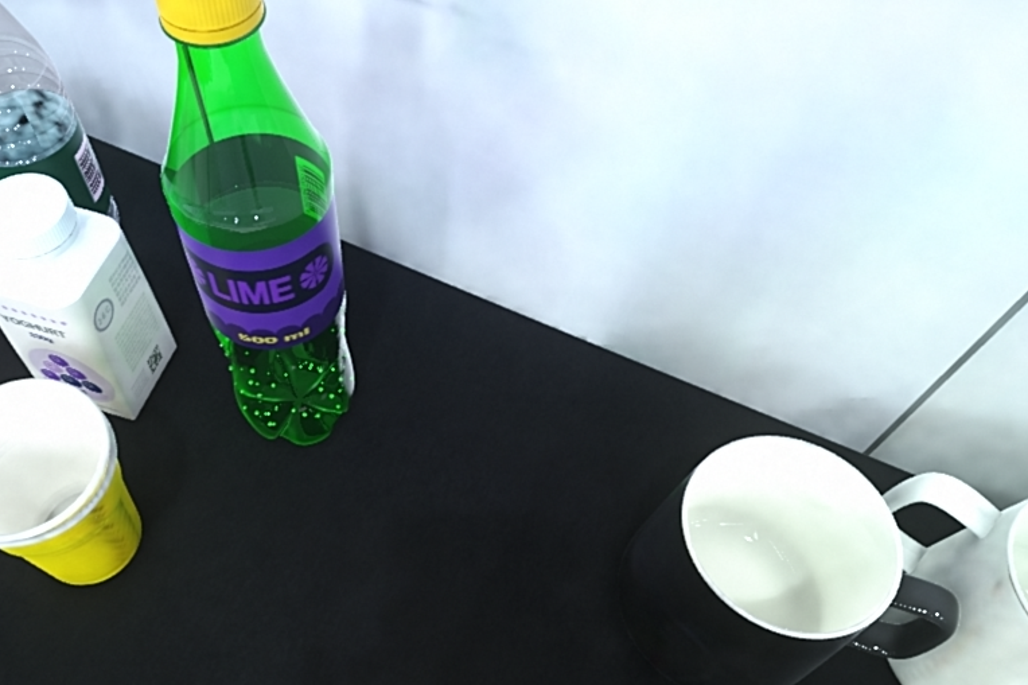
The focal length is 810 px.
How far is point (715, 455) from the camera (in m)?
0.325
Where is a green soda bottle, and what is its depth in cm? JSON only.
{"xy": [259, 170], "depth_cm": 26.9}
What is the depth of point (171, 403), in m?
0.443
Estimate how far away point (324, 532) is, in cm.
40.6
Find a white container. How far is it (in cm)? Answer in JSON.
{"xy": [84, 327], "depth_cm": 37.0}
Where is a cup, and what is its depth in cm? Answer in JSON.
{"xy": [810, 587], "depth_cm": 37.7}
